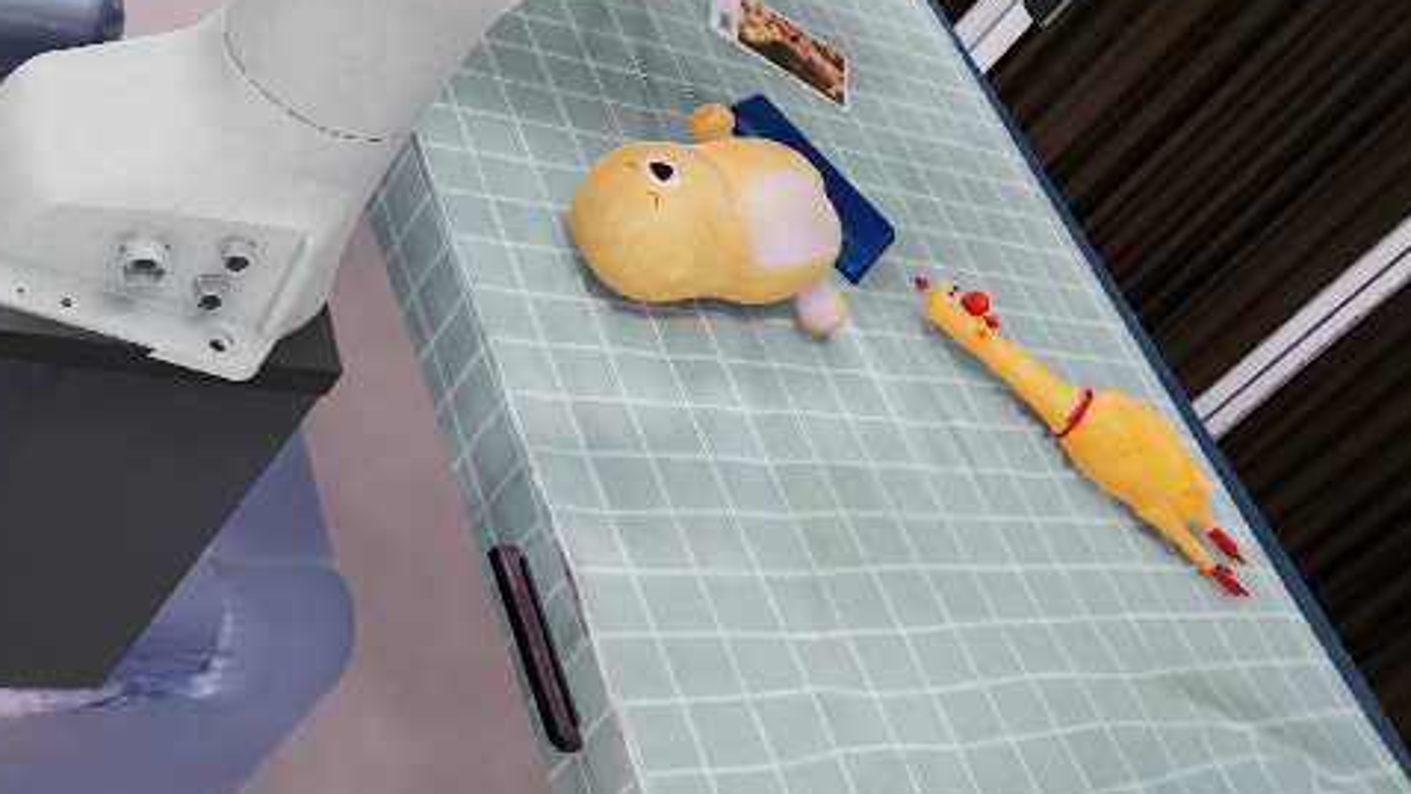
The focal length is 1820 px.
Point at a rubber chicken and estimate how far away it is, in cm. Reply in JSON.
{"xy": [1140, 470], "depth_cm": 130.7}
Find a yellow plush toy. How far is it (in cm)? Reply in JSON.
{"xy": [739, 213], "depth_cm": 114.9}
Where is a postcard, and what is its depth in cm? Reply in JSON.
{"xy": [792, 42], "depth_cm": 154.2}
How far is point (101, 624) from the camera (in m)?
1.091
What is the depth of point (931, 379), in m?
1.307
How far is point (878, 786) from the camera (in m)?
0.993
